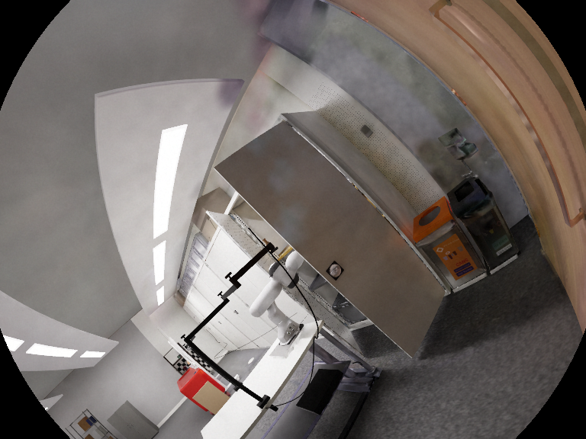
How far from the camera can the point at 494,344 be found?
71.9 centimetres

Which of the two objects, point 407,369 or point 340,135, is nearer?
point 407,369

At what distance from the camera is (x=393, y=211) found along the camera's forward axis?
1.536 metres

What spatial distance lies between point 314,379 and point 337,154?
5.728 feet

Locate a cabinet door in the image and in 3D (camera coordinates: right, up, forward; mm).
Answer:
(405, 295), at (788, -532, 1304)

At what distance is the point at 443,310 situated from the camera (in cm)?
133.6

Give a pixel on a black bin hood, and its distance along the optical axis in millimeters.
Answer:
[462, 206], 1077 millimeters

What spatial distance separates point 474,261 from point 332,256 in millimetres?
1127

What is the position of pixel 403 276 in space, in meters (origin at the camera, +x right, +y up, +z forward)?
(0.774, -0.399, 1.342)

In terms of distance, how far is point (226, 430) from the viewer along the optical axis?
2.674 feet

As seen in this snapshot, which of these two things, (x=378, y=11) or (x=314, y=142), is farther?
(x=314, y=142)

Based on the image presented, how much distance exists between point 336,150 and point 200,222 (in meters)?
2.279

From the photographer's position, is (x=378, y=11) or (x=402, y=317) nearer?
(x=378, y=11)

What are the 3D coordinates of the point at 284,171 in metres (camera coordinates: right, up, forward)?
(-0.050, 0.300, 1.332)

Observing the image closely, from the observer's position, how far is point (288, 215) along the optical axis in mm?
1252

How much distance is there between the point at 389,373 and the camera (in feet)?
4.166

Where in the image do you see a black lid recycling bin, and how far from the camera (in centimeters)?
[494,239], 103.5 centimeters

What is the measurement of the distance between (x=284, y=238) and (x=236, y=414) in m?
1.218

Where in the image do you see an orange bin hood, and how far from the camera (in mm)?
(443,202), 1333 mm

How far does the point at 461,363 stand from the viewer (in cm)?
83.3

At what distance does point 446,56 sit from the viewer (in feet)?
1.531
